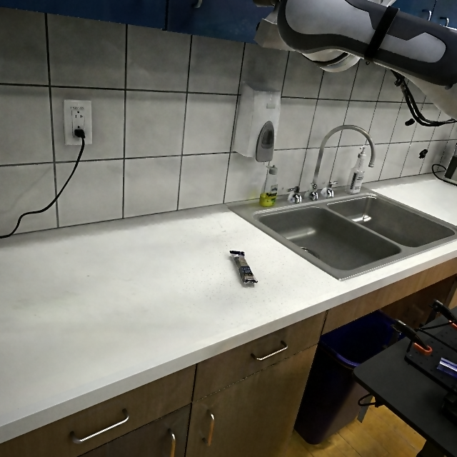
Work out how far the dispenser located at [266, 143] is from the pump bottle located at [358, 168]. I need it in m. Roughly is fine. Format: JSON -> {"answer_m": 0.6}
Tell me the distance from the viewpoint to the socket located at [82, 119]. I need it in m. Roughly is fine. Format: JSON -> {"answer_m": 1.1}
